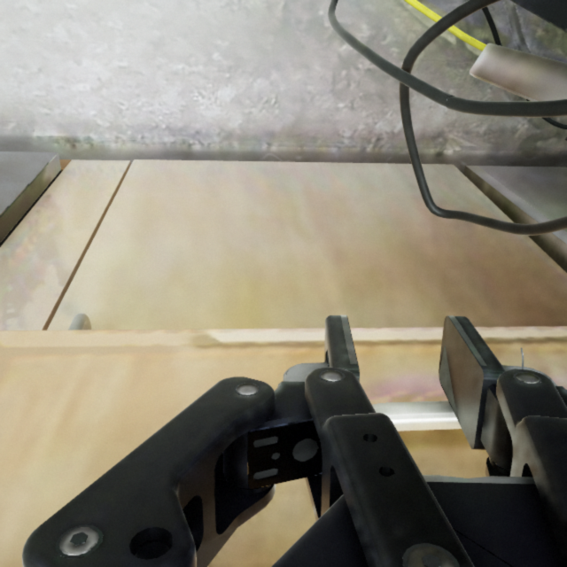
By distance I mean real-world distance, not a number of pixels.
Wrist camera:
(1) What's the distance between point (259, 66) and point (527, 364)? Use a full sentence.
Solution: Going straight from point (259, 66) to point (527, 364) covers 71.0 centimeters.
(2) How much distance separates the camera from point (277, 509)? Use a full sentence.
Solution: In this image, the depth of point (277, 509) is roughly 17.3 centimeters.
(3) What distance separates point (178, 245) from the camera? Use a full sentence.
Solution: The image puts point (178, 245) at a depth of 55.8 centimeters.
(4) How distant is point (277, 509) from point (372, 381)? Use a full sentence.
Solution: The distance separating point (372, 381) and point (277, 509) is roughly 7.2 centimeters.
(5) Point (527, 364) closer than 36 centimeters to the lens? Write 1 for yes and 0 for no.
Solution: 1
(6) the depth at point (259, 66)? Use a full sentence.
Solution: Relative to the camera, point (259, 66) sits at a depth of 84.1 centimeters.
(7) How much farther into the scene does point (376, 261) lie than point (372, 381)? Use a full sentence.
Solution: The difference in camera distance, point (376, 261) minus point (372, 381), is 31.7 centimeters.
